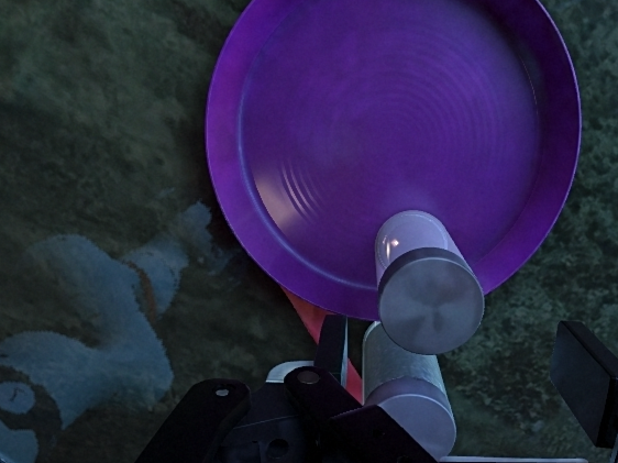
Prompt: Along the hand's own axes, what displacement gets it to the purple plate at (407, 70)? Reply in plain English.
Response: Shift 0.5 centimeters to the left, 8.9 centimeters up and 12.6 centimeters forward.

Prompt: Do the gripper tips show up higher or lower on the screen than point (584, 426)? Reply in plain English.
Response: In the image, the gripper tips appear higher than point (584, 426).

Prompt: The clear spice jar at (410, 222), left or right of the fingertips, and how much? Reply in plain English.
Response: Looks like 0.4 centimeters to the left.

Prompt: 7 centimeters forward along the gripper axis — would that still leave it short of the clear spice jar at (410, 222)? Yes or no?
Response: yes

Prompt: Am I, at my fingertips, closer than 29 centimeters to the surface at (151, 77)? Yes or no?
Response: yes

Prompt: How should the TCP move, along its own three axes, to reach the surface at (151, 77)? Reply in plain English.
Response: The fingertips will meet the surface at (151, 77) after a gripper-frame move of 13.6 centimeters to the left, 8.6 centimeters up and 13.0 centimeters forward.

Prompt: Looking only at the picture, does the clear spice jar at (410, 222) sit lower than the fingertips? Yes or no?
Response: No.

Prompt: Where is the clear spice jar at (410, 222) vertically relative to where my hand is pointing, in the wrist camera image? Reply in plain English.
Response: Looks like 1.8 centimeters up.

